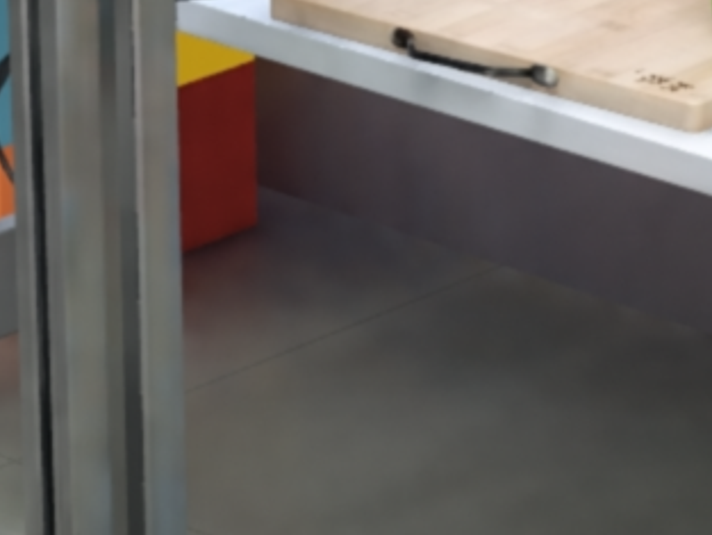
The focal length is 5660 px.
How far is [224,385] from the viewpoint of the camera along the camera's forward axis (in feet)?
15.069

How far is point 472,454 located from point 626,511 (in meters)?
0.163

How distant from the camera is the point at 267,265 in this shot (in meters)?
4.843

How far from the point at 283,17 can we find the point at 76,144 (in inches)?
14.77

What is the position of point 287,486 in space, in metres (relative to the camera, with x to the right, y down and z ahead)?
(-0.053, 0.170, 4.402)

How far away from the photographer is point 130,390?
11.495 feet

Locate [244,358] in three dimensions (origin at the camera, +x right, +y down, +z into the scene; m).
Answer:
(-0.091, 0.075, 4.647)

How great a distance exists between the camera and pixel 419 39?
3.673 metres

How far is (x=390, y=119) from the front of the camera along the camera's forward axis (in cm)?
488.4

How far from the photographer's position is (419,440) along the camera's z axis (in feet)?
14.710

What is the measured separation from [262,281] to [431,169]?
0.182 metres

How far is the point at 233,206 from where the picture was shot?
4.901 meters

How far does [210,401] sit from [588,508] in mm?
369

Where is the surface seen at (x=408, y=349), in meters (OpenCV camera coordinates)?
(0.043, 0.067, 4.662)

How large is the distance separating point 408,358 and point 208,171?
322 millimetres

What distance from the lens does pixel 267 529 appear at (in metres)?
4.326

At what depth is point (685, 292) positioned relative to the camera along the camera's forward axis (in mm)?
4693
